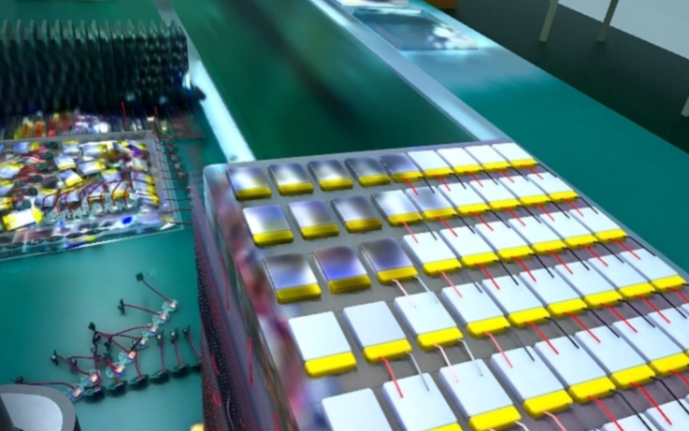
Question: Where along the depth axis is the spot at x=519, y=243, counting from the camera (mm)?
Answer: roughly 298 millimetres

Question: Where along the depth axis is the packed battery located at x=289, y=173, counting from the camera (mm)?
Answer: roughly 329 millimetres

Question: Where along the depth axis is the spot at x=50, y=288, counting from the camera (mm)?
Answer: roughly 587 millimetres

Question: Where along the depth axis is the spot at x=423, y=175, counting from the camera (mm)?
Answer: roughly 354 millimetres

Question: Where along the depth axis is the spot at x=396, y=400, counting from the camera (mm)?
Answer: roughly 206 millimetres

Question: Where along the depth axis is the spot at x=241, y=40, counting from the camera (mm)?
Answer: roughly 1323 millimetres

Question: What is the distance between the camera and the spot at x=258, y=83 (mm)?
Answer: roughly 1122 millimetres

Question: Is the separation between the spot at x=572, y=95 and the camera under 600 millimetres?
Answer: no

